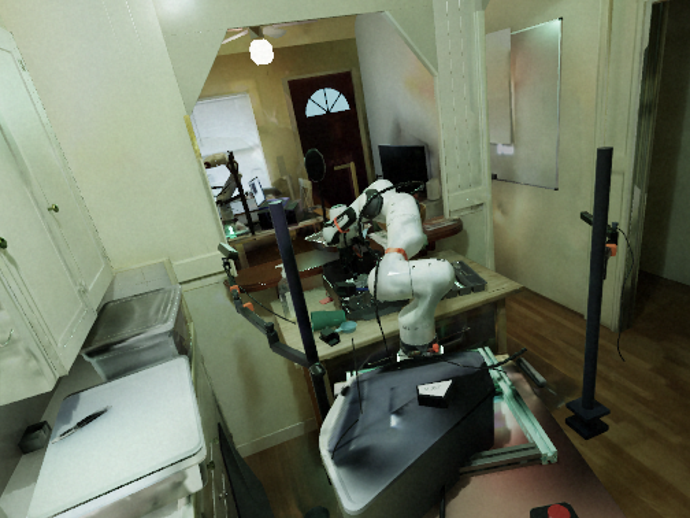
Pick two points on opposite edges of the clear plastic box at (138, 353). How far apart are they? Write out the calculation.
Real span: about 39.4 cm
Endpoints: (101, 376), (188, 324)
Span in pixels = sqrt((188 - 101)^2 + (376 - 324)^2) = 101 px
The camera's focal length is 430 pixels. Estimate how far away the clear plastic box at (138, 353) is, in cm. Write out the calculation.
Depth = focal length * real span / span in pixels = 430 * 39.4 / 101 = 167.7 cm
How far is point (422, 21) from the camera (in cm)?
207.0
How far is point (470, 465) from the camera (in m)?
1.04
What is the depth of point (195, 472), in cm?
110.3
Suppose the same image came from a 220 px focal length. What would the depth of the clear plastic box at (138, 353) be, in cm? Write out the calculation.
Depth = focal length * real span / span in pixels = 220 * 39.4 / 101 = 85.8 cm
